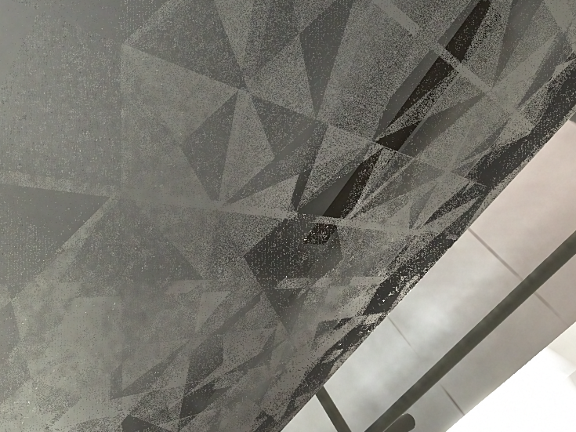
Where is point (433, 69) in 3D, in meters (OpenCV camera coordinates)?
(0.049, -0.049, 0.147)

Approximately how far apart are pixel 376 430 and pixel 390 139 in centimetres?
82.7

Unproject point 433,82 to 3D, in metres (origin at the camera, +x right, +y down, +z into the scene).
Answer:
(0.051, -0.046, 0.152)

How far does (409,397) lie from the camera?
2.647 feet

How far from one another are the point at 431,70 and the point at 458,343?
70.9 centimetres

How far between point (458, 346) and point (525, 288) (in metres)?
0.154

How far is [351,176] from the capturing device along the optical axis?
16.6 cm

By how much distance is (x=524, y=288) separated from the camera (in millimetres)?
684

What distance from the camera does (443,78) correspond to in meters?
0.153

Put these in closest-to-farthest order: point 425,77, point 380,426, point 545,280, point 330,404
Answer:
point 425,77 < point 545,280 < point 380,426 < point 330,404

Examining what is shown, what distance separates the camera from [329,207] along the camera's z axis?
6.82 inches

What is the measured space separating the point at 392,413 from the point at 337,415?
0.140 m

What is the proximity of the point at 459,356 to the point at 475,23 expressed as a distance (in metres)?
0.721

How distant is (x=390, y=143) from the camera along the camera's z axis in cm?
16.4

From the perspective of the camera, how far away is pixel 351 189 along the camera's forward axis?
0.172 meters

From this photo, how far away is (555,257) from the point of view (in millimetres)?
657

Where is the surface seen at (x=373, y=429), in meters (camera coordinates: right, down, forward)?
(0.167, 0.412, 0.854)

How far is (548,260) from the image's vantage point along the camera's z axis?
2.177 ft

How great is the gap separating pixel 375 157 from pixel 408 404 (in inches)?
30.22

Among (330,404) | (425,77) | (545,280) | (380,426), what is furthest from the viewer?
(330,404)

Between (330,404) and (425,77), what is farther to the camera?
(330,404)

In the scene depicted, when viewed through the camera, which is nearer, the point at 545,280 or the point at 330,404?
the point at 545,280

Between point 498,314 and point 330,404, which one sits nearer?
point 498,314
